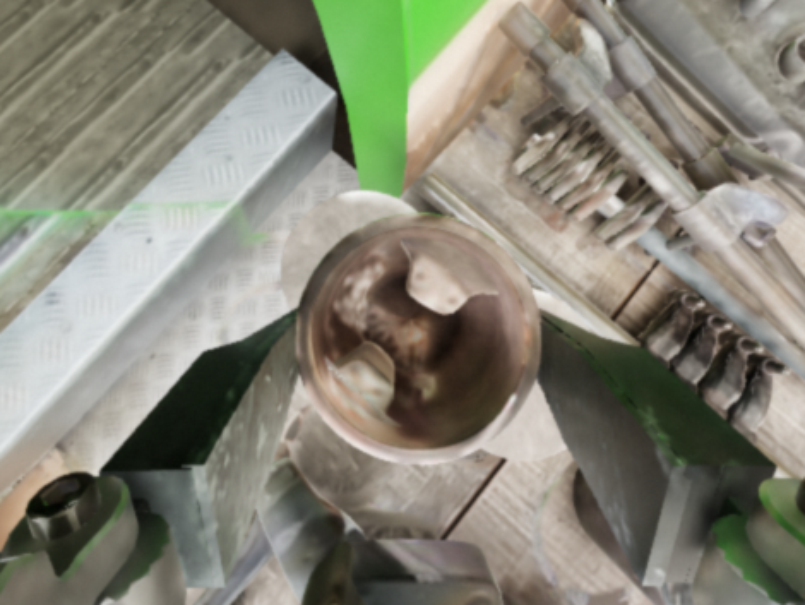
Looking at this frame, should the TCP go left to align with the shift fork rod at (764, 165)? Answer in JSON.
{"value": false}

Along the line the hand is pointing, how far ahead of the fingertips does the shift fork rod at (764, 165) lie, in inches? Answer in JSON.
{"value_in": 4.5}

